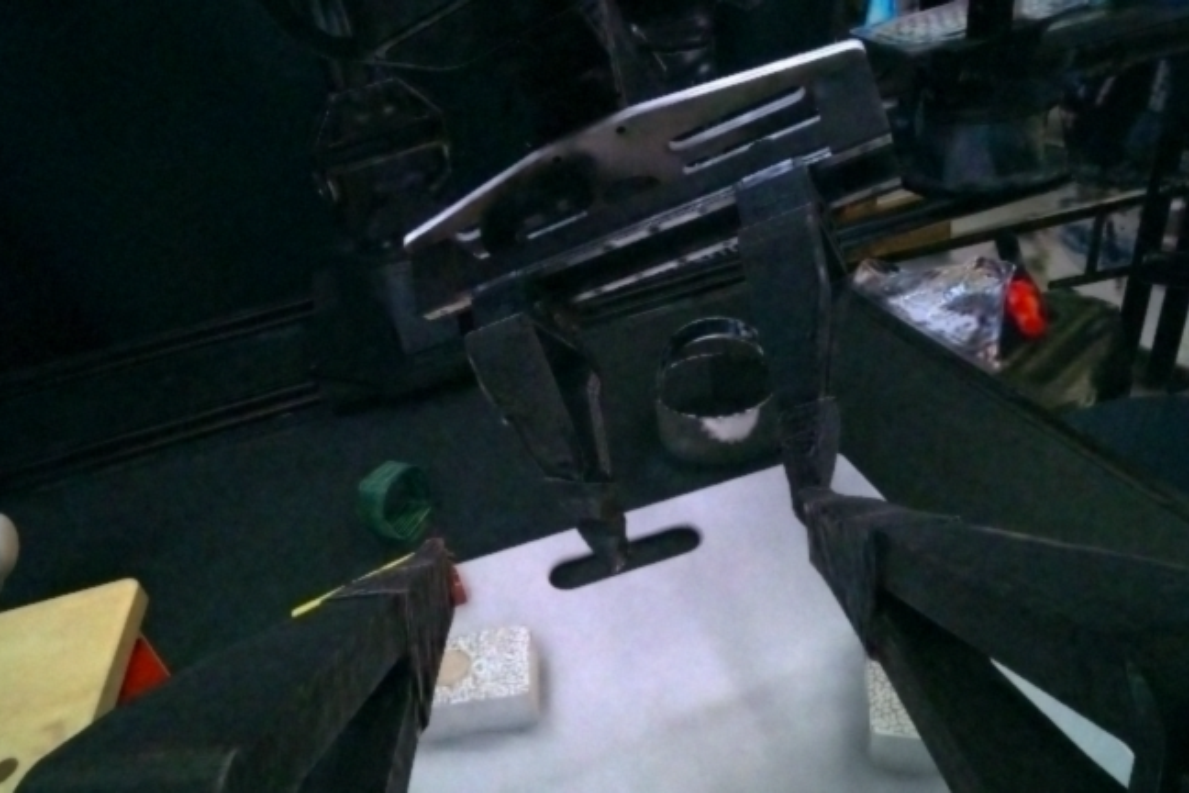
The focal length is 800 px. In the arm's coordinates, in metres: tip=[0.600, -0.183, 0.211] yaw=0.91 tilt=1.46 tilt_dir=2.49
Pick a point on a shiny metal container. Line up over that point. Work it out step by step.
Shiny metal container: pixel (716, 448)
Where the gripper would land: below the image
Offset right in the image ~ 0.053 m
Offset up in the image ~ 0.263 m
Image right, in the arm's axes = (cos(yaw), sin(yaw)) = (cos(0.91), sin(0.91)) = (0.614, 0.790)
Image up, in the arm's axes = (-sin(yaw), cos(yaw)) = (-0.790, 0.614)
Move = offset right * image right + offset up * image up = 0.053 * (0.614, 0.790) + 0.263 * (-0.790, 0.614) = (-0.175, 0.203) m
New position = tip + move = (0.600, -0.183) + (-0.175, 0.203) = (0.425, 0.020) m
Distance to move = sqrt((-0.175)**2 + 0.203**2) = 0.268 m
Already lined up (within 0.02 m)? 0.268 >= 0.02, so no
